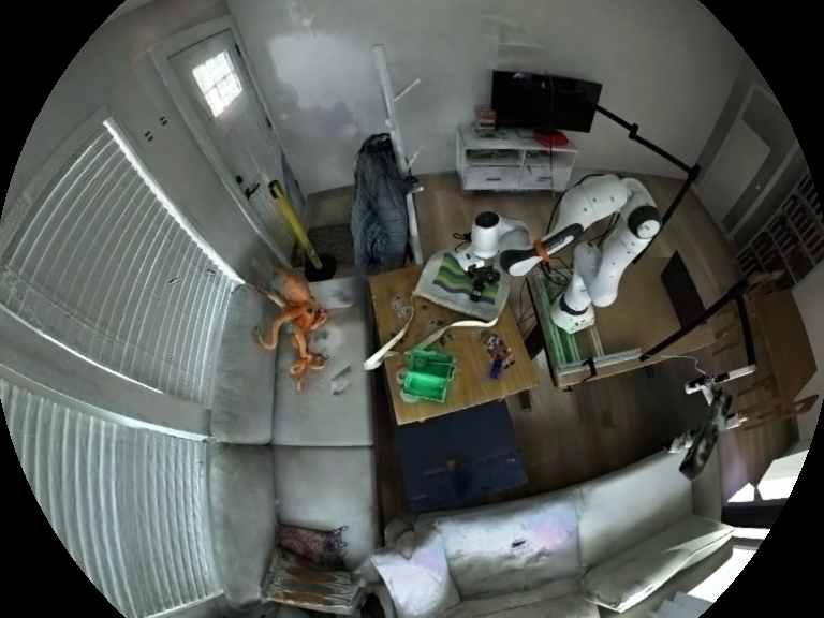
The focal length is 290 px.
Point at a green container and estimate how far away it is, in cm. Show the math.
Location: (423, 387)
Edges: (422, 397), (433, 350)
Size in the image = sqrt((433 - 422)**2 + (397 - 350)**2) = 48 px
True size ~ 15.9 cm
Depth = focal length * true size / size in the image = 290 * 15.9 / 48 = 96.1 cm
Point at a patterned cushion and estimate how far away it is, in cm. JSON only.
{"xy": [290, 582], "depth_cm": 89.6}
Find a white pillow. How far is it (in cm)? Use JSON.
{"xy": [408, 583], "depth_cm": 90.8}
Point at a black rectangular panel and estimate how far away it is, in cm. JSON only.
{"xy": [691, 299], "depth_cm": 98.6}
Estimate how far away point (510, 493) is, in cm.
150.3
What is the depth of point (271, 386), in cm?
147.9
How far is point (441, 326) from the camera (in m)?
1.047
